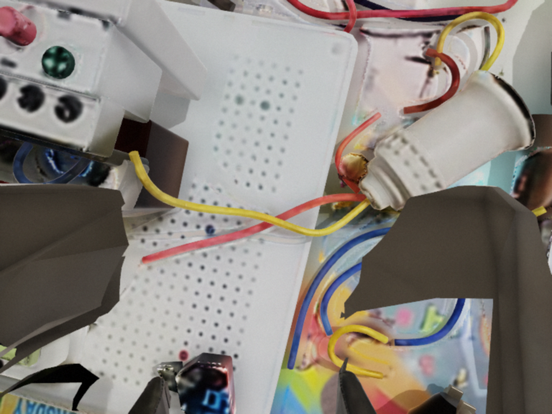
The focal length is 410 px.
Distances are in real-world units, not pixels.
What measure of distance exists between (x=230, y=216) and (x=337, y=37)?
0.302 feet

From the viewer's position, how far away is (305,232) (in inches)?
6.50

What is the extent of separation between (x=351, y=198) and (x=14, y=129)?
0.125m

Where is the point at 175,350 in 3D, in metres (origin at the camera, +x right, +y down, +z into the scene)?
(-0.045, 0.065, 0.184)

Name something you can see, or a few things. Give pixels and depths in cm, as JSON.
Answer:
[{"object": "white lamp socket", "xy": [435, 143], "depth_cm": 15.9}]

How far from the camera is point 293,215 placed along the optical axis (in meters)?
0.176

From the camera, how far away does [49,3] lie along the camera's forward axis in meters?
0.100

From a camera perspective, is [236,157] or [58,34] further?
[236,157]

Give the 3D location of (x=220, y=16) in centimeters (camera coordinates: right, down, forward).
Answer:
(-2.5, -8.5, 18.3)

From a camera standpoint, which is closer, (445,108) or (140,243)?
(445,108)

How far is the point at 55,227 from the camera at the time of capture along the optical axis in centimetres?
1.7

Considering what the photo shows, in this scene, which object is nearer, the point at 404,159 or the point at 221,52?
the point at 404,159

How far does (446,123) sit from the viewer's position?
0.524 feet

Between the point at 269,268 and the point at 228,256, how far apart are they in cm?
1.9

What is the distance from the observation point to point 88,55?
0.096 metres

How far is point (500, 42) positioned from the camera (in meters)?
0.177

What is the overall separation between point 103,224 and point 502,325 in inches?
0.70

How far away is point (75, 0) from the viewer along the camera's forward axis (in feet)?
0.326
